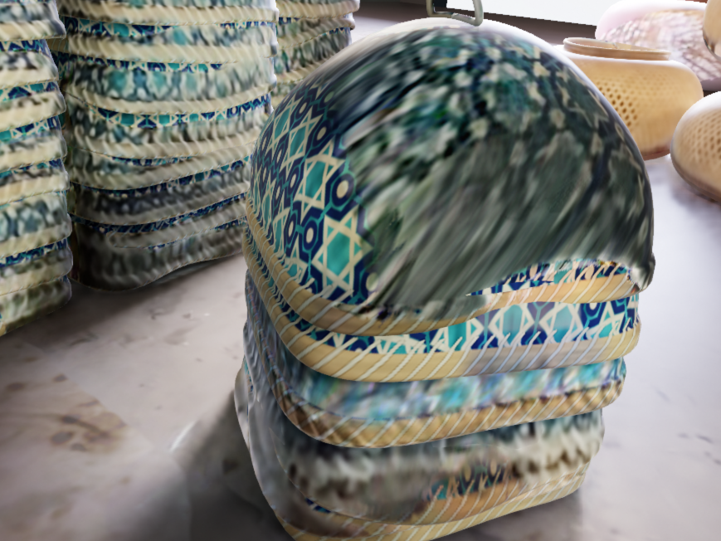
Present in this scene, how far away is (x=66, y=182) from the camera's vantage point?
595mm

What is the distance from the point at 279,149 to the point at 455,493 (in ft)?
0.696

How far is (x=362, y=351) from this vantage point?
1.055 feet

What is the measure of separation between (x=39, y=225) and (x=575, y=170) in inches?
17.77

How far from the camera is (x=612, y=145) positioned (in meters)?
0.337

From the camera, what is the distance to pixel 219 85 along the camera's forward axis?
2.103 feet

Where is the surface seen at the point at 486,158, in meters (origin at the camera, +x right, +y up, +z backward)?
(0.058, 0.052, -0.311)

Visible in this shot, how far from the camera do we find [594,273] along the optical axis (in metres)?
0.346

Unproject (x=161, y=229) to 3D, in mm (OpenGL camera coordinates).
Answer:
(-193, 40, -653)

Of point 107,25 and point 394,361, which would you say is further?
point 107,25

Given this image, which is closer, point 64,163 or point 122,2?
point 122,2

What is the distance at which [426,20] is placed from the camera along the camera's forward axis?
0.366 meters

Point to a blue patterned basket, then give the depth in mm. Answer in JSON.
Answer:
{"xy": [443, 357], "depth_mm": 330}

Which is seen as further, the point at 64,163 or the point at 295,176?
the point at 64,163

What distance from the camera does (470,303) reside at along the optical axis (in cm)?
32.5

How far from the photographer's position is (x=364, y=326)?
314mm

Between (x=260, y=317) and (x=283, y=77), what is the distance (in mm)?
455

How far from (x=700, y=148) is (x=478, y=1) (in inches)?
32.79
